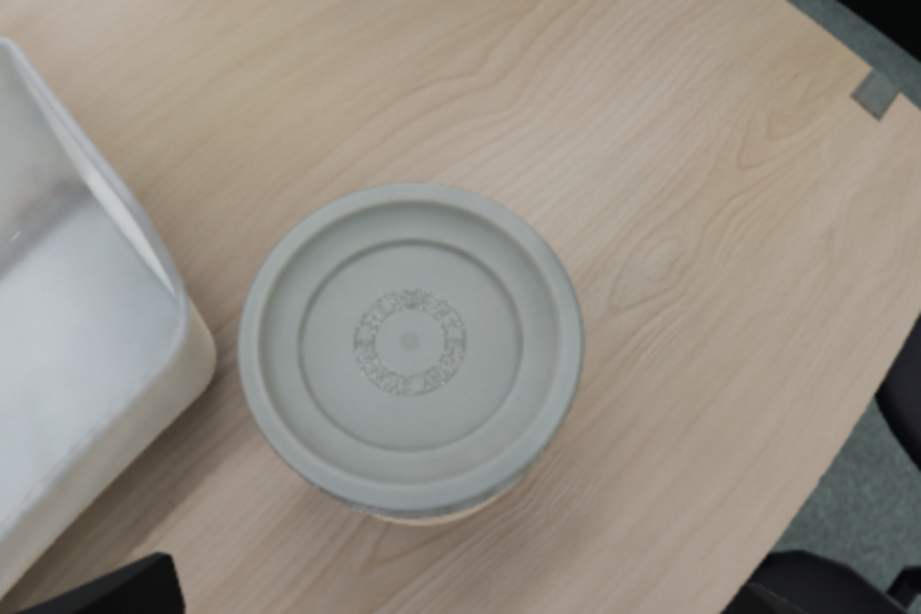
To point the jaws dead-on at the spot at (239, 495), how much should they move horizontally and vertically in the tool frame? left 8.0 centimeters, down 4.6 centimeters
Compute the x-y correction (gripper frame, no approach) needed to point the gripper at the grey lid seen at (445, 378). left 0.4 centimeters, up 1.9 centimeters
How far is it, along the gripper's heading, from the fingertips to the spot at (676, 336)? 14.4 centimeters
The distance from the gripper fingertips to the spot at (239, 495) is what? 13.4 centimeters
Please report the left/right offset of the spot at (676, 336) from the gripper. right 7.8 centimeters
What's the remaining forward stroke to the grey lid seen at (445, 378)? 5.4 centimeters
